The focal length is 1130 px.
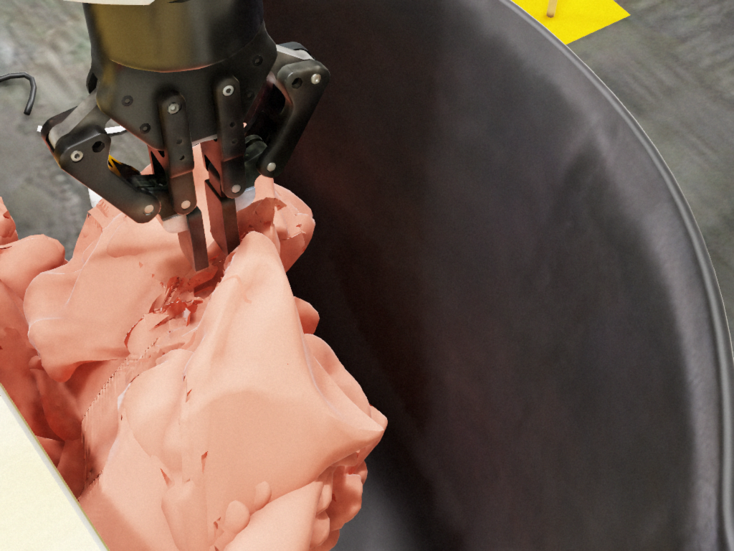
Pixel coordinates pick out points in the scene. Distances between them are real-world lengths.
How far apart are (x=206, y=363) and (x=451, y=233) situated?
0.17 meters

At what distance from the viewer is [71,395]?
612 millimetres

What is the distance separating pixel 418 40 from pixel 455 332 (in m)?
0.16

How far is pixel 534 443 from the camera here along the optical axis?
57.6 centimetres

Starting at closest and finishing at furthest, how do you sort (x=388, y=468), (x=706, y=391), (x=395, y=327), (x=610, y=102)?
(x=706, y=391)
(x=610, y=102)
(x=395, y=327)
(x=388, y=468)

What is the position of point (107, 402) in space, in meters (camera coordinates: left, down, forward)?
(0.130, 0.064, 0.565)

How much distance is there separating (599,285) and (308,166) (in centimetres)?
24.5

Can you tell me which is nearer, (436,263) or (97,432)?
(97,432)

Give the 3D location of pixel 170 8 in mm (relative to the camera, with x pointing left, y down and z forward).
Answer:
(75, -102, 434)

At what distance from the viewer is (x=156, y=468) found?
50.9 centimetres

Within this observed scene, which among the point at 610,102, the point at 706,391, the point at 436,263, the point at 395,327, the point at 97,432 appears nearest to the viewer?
the point at 706,391

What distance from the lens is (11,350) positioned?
0.63 metres

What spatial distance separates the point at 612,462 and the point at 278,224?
235 millimetres

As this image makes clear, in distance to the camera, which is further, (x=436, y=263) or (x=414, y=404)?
(x=414, y=404)

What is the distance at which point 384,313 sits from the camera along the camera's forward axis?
71.1 centimetres

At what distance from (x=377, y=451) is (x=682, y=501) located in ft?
1.16

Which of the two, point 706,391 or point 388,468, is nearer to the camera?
point 706,391

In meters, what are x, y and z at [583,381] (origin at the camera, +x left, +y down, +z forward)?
(-0.101, 0.050, 0.531)

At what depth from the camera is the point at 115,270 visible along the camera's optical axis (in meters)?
0.61

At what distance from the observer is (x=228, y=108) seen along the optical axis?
1.632ft

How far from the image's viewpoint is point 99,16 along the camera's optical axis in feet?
1.47

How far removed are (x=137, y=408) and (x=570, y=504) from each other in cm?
20.8

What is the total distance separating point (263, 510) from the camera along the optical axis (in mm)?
532
